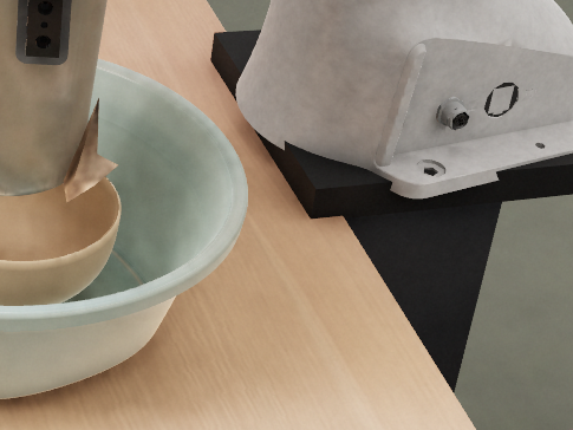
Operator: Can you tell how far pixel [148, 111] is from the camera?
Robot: 90.2 cm
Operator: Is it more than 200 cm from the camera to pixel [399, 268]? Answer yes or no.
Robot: no
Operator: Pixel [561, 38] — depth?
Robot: 101.0 cm
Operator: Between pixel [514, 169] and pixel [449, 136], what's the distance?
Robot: 4.2 cm
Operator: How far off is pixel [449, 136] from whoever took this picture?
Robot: 99.9 cm
